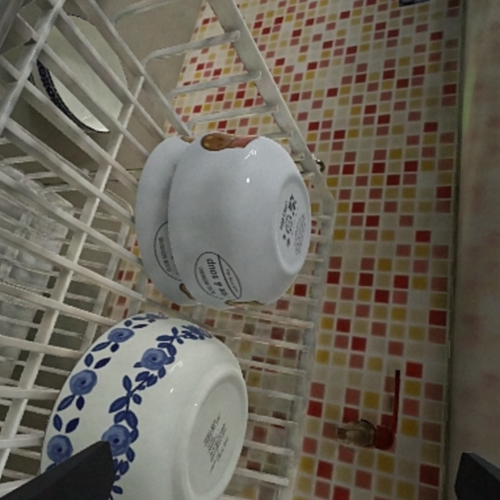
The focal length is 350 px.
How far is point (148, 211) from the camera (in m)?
0.236
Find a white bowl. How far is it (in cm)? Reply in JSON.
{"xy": [265, 215], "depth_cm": 22.7}
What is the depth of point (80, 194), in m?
0.602
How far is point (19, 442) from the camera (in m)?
0.179
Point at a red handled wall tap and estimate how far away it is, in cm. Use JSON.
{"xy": [356, 433], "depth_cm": 40.6}
